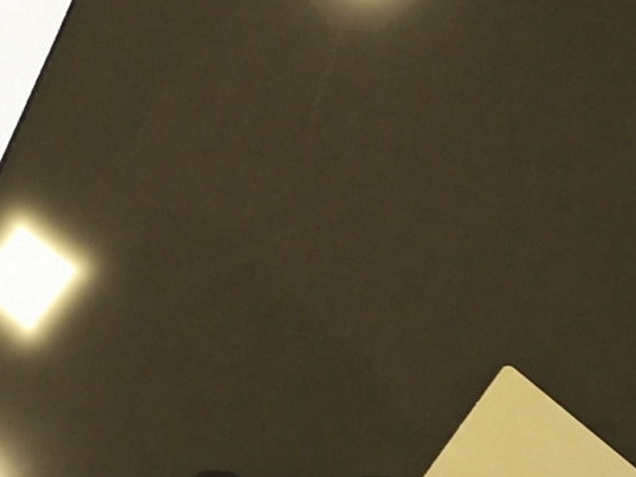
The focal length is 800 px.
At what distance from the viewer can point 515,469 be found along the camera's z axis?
0.17 m

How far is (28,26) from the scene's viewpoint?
176 mm

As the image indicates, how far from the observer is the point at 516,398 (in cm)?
17.5

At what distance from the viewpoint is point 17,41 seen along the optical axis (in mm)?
175

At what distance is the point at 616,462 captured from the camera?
0.18 meters
